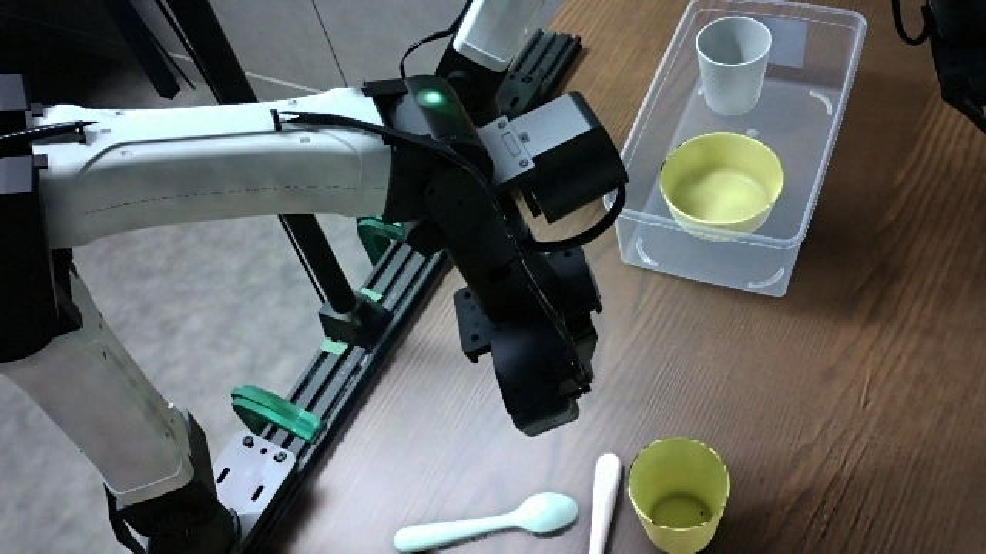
Question: How wide do my fingers need to spread to hold the light gray cup at pixel (735, 37), in meters? Leave out the unit.
Answer: 0.068

Question: For this image, determine the depth of the light gray cup at pixel (735, 37). Measure in meters. Leave out the unit.
Answer: 1.030

Question: Which has the lower depth value, the mint green spoon at pixel (549, 503) or the yellow bowl at pixel (710, 171)?
Answer: mint green spoon

Question: Need to know how long the light gray cup at pixel (735, 37) is before moving on. Measure in meters. Leave out the unit.
Answer: 0.103

